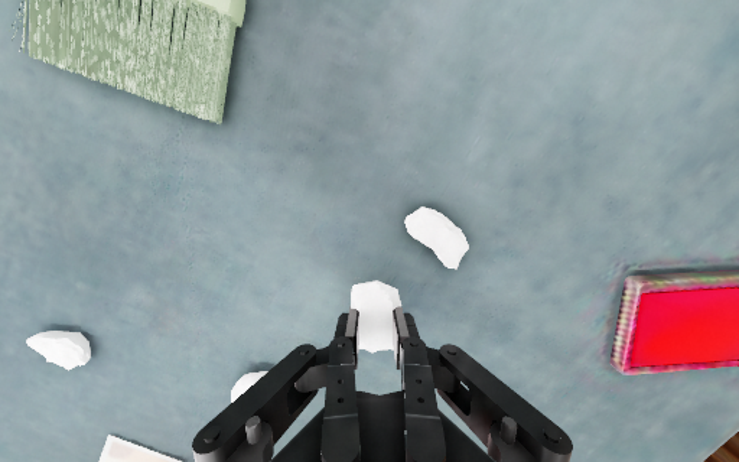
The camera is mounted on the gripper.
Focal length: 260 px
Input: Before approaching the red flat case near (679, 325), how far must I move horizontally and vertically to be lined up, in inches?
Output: Move the gripper 9.4 in to the right and 0.7 in down.
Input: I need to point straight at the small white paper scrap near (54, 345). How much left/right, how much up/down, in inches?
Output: About 10.3 in to the left and 1.5 in down.
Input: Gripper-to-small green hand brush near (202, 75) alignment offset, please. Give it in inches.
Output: 4.4 in to the left and 6.3 in up to line up with the small green hand brush.
